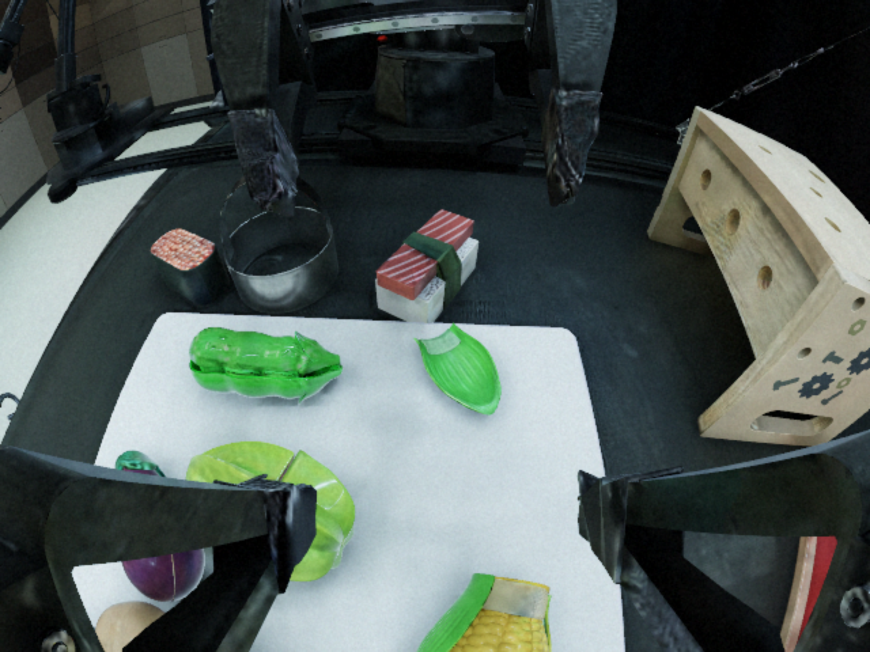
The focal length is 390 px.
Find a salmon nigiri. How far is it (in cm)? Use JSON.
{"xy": [437, 277], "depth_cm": 22.7}
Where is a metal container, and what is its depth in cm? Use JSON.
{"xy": [303, 281], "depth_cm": 22.8}
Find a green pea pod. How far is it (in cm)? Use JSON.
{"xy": [235, 359], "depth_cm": 17.0}
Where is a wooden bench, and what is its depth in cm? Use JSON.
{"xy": [819, 333], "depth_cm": 11.4}
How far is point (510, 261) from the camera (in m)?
0.280
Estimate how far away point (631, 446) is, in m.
0.188
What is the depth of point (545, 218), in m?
0.321
